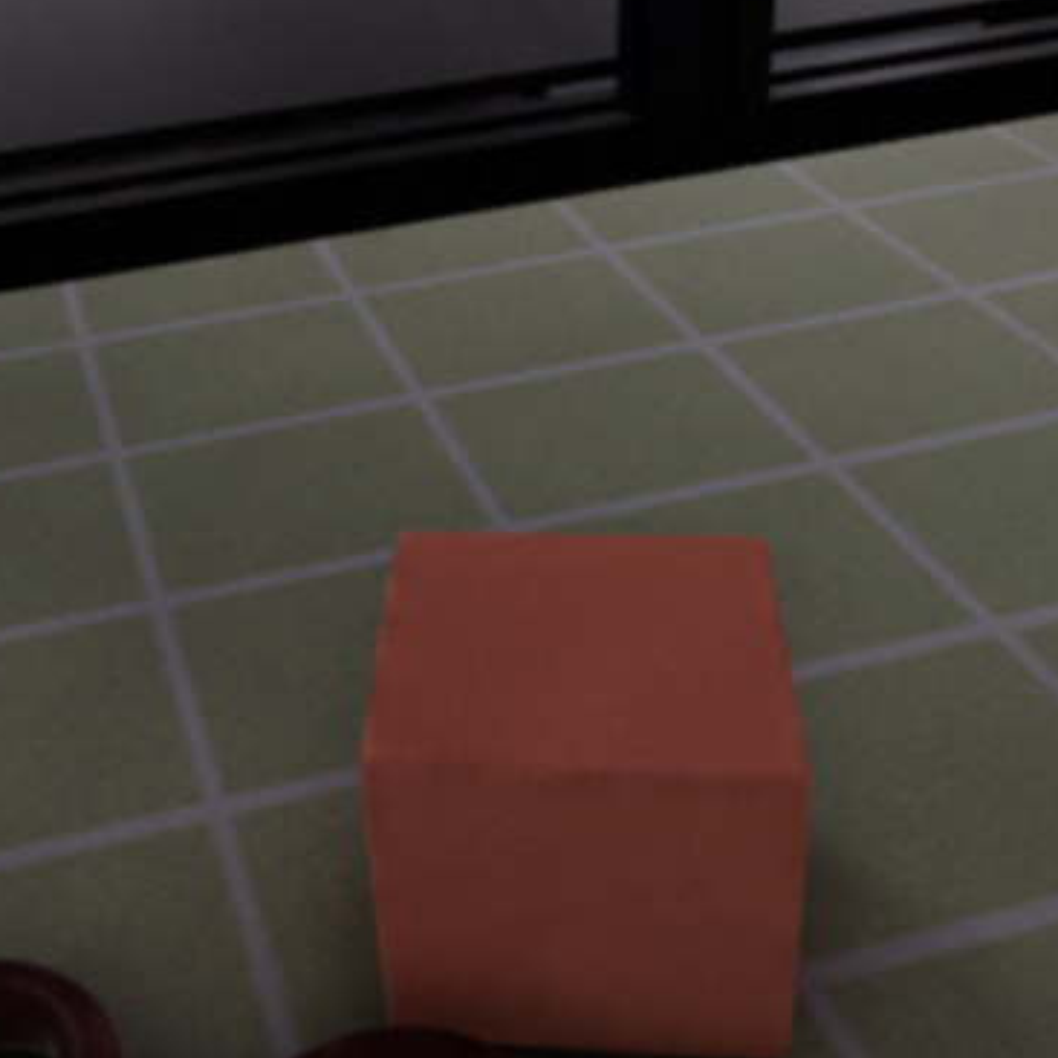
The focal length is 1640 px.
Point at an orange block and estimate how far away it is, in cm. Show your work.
Pixel: (518, 900)
Edge pixels: (568, 1049), (599, 535)
Span in the image = sqrt((599 - 568)**2 + (1049 - 535)**2) = 515 px
Real span ~ 4.6 cm
Distance from the camera = focal length * real span / span in the image = 1640 * 4.6 / 515 = 14.6 cm
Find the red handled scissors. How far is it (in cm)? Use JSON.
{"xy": [41, 995], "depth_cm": 14.4}
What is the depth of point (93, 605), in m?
0.21
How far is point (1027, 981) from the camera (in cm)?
14.9
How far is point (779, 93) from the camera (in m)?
0.45
